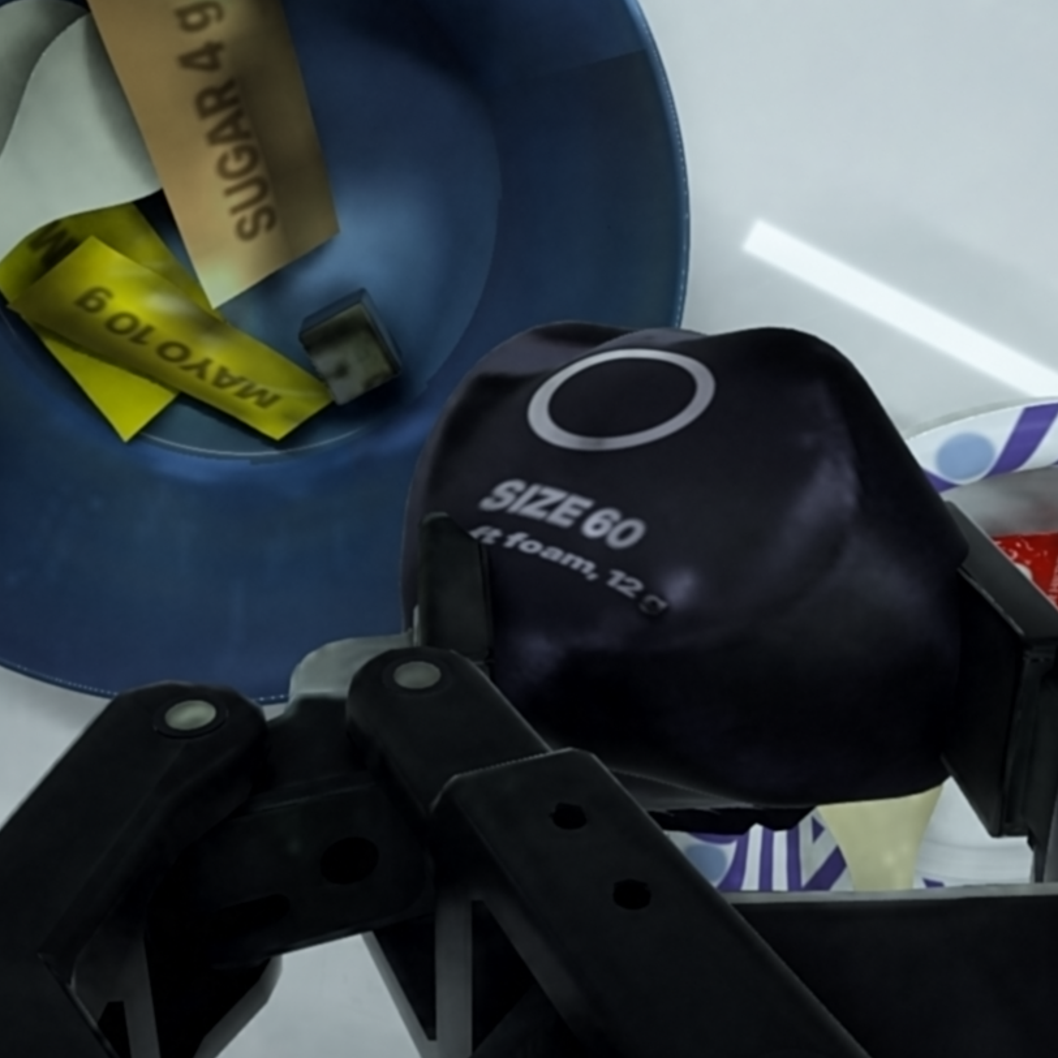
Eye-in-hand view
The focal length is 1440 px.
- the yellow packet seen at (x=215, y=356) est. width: 1.9 centimeters
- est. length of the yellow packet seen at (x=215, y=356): 6.4 centimeters
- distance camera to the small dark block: 30.4 centimeters
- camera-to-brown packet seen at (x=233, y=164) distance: 29.7 centimeters
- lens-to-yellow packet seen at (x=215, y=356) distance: 31.1 centimeters
